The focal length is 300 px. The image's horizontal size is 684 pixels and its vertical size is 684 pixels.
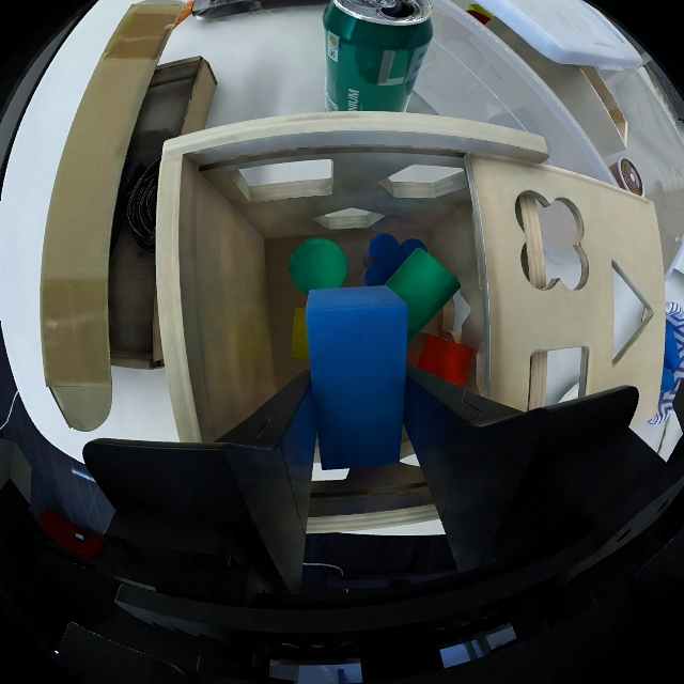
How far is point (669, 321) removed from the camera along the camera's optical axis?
0.22 m

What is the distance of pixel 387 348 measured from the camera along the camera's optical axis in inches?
3.45

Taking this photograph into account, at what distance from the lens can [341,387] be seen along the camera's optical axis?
0.09 meters

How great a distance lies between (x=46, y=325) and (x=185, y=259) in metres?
0.10

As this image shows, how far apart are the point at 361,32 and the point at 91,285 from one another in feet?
0.60

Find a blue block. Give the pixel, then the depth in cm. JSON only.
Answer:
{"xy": [360, 358], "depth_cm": 8.8}

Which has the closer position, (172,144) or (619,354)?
(172,144)

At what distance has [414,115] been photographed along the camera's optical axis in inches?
2.96

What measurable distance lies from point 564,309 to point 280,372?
178 mm

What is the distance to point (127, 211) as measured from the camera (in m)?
0.17

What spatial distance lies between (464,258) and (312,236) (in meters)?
0.10

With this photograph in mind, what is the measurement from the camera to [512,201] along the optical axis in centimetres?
8.9

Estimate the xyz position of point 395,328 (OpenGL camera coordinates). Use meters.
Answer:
(0.015, 0.004, -0.086)

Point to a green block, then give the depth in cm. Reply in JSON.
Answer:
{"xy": [323, 253], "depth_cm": 14.5}

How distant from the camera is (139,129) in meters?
0.17

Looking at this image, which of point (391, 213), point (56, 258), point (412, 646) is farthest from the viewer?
point (391, 213)

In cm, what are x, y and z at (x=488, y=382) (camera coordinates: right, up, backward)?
(5.1, -1.4, -9.6)

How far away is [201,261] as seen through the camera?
0.09 m

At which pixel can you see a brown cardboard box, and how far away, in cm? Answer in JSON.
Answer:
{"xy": [84, 217], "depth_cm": 10.2}

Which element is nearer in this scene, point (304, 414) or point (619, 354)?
point (304, 414)
